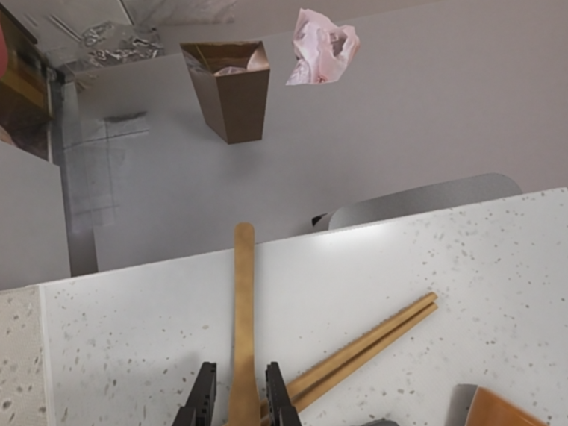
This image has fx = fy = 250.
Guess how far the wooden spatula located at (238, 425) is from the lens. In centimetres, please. 14.5 cm
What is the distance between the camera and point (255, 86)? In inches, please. 28.2 in
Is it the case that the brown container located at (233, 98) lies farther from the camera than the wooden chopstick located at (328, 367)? Yes
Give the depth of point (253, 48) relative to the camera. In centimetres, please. 66.5 cm
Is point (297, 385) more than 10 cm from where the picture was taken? Yes
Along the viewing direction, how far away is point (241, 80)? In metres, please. 0.679 m
